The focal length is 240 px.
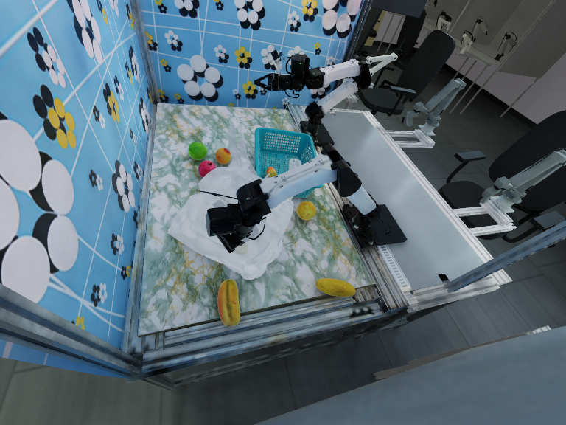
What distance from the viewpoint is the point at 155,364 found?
0.590 metres

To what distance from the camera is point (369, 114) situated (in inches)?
64.07

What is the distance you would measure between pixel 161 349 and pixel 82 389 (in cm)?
84.8

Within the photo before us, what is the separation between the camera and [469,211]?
3.848ft

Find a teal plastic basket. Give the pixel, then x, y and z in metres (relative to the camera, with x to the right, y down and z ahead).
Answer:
[303,144], at (0.096, -0.319, 1.132)

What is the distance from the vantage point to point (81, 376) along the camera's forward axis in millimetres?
1082

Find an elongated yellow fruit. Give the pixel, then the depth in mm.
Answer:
[336,287], 721 mm

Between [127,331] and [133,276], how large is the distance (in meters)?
0.150

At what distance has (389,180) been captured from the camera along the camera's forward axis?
3.910 ft

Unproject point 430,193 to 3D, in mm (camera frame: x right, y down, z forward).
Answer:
(742, -94, 1201)

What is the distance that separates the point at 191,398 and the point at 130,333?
29.56 inches

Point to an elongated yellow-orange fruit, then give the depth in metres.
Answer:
(229, 312), 0.613 metres

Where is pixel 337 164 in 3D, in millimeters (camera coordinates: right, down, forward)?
(126, -111, 548)

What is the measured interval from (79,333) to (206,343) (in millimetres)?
350

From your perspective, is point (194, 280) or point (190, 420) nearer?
point (194, 280)

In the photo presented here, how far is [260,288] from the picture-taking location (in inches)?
28.40

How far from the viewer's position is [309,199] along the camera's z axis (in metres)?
0.999

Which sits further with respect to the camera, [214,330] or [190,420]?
[190,420]

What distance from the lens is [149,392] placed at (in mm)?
1094

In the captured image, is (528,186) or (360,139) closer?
(528,186)
